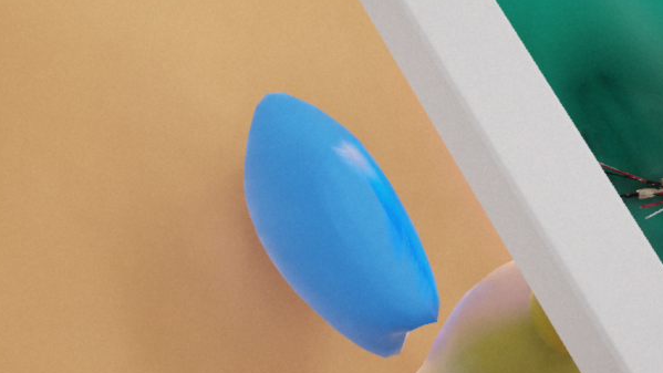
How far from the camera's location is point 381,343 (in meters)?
0.561

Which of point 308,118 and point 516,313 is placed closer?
point 516,313

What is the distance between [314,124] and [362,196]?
43mm

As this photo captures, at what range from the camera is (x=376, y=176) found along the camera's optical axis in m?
0.551

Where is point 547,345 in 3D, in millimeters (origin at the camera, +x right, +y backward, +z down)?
(69, -430, 51)

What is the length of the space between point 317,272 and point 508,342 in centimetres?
13.4

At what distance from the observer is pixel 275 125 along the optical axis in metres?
0.578

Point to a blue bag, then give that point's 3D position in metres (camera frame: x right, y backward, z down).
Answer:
(335, 194), at (0.002, -0.542, 0.003)

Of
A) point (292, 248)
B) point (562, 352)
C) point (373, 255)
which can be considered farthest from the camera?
point (292, 248)

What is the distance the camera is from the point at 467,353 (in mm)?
455

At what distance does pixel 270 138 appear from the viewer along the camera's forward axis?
1.892 feet

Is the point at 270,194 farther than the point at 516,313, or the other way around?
the point at 270,194

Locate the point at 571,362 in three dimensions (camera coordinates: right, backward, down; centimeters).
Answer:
(7.7, -43.0, 5.6)

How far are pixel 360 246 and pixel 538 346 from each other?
0.121 metres

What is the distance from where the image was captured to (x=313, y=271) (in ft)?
1.831

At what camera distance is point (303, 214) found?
55.3cm

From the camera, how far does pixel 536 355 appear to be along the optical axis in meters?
0.433

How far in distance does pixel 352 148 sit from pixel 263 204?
54 millimetres
